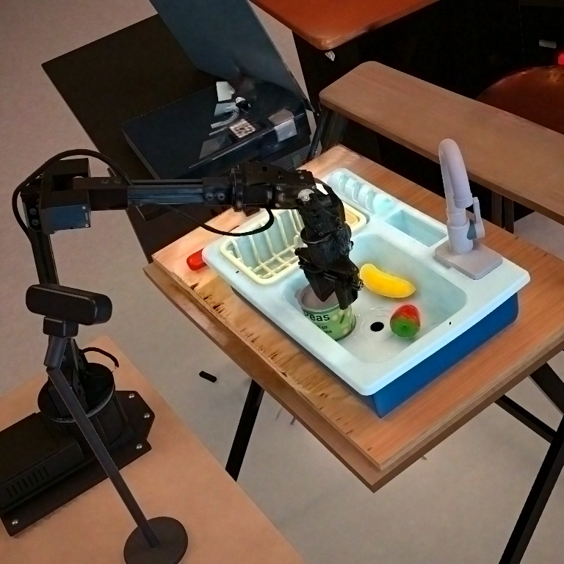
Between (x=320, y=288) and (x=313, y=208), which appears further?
(x=320, y=288)

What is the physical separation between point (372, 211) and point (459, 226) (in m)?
0.173

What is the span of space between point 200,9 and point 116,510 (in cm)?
111.4

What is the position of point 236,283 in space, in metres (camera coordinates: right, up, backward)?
(-0.060, -0.002, -1.226)

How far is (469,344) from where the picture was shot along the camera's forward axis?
111.3 cm

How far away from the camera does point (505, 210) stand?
239.9cm

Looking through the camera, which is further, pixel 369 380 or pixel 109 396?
pixel 109 396

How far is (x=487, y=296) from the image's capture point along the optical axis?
1.089 meters

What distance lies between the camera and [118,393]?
49.94 inches

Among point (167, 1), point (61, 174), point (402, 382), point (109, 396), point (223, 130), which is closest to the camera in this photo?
point (61, 174)

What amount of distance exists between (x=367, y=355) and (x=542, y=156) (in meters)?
0.377

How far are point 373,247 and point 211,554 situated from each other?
1.513 feet

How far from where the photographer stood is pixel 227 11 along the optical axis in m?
1.771

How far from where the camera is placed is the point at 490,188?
1.243 metres

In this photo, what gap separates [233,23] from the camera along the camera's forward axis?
179.5cm

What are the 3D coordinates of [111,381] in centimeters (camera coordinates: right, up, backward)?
(-21.7, -12.6, -116.2)

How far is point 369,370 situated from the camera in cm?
104.5
